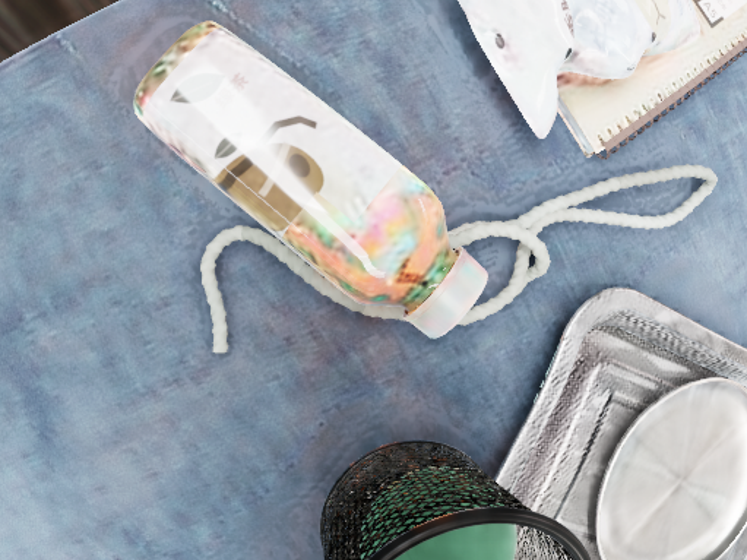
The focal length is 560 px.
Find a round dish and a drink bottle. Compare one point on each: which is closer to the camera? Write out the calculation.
Round dish: at (648, 489), depth ≈ 26.7 cm
Drink bottle: at (392, 260), depth ≈ 22.4 cm
Depths: 22.4 < 26.7
Closer: drink bottle
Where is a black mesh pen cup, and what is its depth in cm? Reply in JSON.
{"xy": [348, 538], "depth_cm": 17.0}
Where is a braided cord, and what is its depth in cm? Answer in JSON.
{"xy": [491, 306], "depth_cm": 27.3}
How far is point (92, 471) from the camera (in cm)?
27.4
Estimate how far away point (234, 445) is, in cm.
27.5
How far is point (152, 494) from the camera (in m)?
0.273
